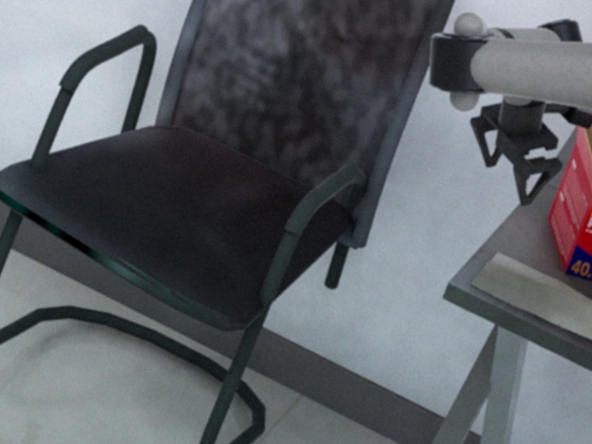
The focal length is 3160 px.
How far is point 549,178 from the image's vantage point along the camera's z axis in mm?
4164

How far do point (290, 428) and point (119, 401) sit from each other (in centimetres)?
30.0

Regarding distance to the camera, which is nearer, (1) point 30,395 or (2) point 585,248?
(2) point 585,248

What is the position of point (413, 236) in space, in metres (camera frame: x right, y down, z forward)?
(0.194, 0.023, 5.222)

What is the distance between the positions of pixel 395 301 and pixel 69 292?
1.923 ft

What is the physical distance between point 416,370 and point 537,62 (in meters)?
1.673

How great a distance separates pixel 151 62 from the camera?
17.039ft

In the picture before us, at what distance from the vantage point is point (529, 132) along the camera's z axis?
4142 millimetres

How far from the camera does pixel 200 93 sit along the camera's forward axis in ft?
16.909

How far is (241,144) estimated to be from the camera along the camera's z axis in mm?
5162

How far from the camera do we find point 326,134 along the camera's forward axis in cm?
507.6

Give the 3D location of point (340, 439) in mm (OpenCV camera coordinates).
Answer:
(75, 366, 5326)

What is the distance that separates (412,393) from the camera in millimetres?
5334

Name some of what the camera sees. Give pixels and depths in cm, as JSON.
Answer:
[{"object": "black mesh chair", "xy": [245, 141], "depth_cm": 515.5}, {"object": "grey flat sheet", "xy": [568, 310], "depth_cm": 432.4}]

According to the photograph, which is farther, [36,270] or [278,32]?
[36,270]

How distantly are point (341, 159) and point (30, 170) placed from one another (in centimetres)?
51.0

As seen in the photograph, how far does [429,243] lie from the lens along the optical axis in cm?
521.6

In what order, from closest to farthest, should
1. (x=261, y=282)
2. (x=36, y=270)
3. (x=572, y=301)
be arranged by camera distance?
(x=572, y=301) → (x=261, y=282) → (x=36, y=270)
